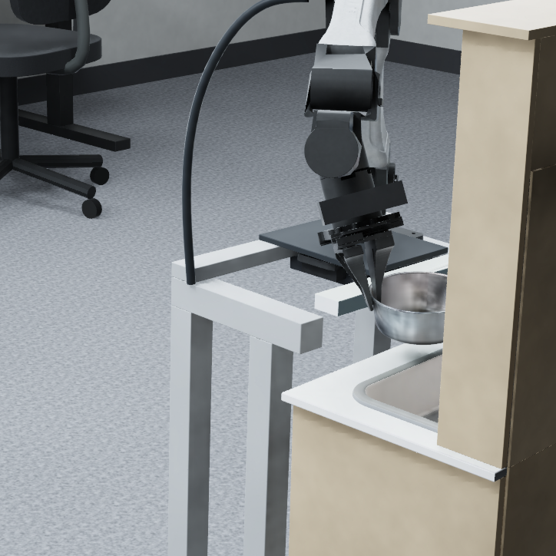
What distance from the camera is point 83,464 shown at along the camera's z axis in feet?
9.84

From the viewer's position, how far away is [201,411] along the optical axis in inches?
83.62

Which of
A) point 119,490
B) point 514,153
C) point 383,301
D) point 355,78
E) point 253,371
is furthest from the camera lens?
point 119,490

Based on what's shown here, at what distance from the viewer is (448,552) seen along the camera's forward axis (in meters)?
1.61

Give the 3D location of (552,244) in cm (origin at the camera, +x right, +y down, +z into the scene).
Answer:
(26.3, -3.2, 150.9)

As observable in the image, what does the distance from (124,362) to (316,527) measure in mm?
1806

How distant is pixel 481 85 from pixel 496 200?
108 millimetres

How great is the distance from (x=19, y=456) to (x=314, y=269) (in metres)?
1.10

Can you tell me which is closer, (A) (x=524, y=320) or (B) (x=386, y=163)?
(A) (x=524, y=320)

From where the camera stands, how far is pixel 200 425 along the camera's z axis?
6.985 feet

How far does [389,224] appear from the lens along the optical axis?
1.70m

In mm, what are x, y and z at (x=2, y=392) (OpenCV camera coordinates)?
(-580, 242, 3321)

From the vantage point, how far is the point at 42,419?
3195 mm

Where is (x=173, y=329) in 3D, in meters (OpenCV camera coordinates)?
(-0.139, 0.069, 2.097)

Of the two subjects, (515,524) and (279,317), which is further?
(279,317)

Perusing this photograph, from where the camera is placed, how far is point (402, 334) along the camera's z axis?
5.784ft

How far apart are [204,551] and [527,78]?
3.319 feet

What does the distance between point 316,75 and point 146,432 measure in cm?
155.8

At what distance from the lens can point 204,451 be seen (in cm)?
214.8

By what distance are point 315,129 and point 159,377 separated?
6.016 feet

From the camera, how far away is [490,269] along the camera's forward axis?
1.50m

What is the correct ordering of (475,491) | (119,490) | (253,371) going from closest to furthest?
(475,491), (253,371), (119,490)

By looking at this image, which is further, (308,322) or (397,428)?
(308,322)
